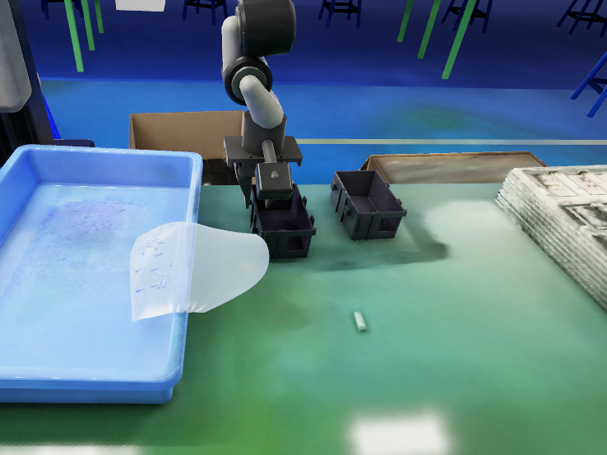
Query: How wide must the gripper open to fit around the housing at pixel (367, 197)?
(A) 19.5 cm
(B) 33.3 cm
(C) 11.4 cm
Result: (C) 11.4 cm
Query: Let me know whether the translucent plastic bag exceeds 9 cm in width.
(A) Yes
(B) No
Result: (A) Yes
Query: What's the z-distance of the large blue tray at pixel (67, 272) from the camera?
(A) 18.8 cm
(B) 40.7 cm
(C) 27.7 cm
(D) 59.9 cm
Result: (D) 59.9 cm
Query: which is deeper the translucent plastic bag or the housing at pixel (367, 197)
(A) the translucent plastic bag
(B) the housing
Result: (B) the housing
